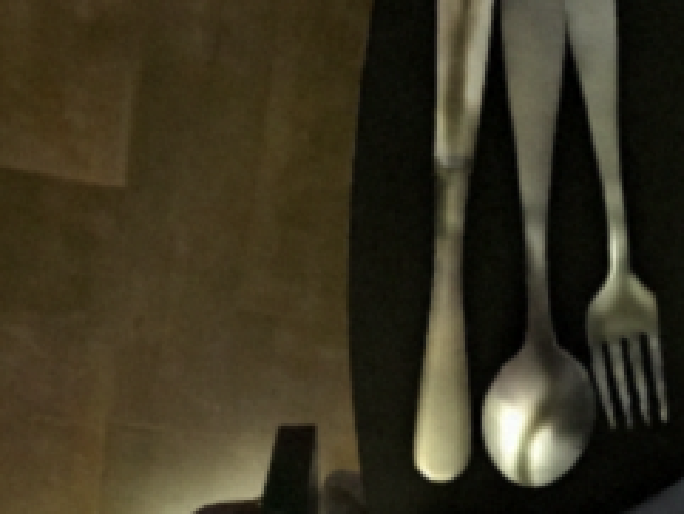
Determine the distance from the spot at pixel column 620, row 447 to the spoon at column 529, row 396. 2.1 inches
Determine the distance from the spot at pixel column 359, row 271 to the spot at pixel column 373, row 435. 2.5 inches
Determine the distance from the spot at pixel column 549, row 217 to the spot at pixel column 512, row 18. 2.5 inches
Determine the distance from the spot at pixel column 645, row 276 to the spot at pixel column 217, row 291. 32.2 inches
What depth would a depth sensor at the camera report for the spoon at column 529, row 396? 10.7 inches
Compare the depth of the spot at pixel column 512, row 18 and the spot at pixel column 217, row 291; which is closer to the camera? The spot at pixel column 512, row 18
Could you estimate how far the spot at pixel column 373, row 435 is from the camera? 11.7 inches
